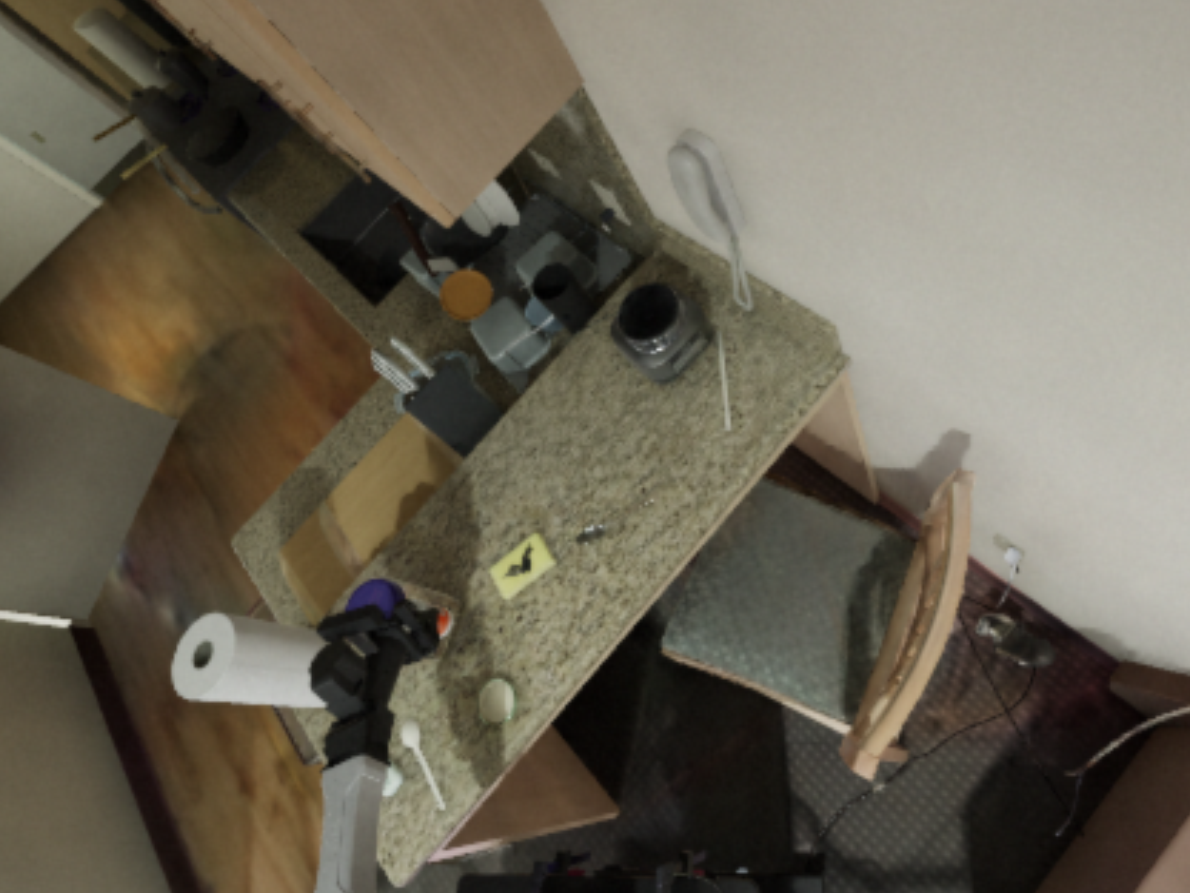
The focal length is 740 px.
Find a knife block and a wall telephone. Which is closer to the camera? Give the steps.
Knife block: pixel (472, 417), depth ≈ 157.8 cm
Wall telephone: pixel (726, 209), depth ≈ 112.2 cm
Depths: 112.2 < 157.8
Closer to the camera: wall telephone
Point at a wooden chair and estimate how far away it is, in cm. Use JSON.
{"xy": [811, 592], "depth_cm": 151.1}
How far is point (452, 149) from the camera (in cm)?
108.6
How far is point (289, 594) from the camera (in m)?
1.696
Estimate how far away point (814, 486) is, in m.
2.262
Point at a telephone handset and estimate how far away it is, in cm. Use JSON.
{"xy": [686, 172], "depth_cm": 102.9}
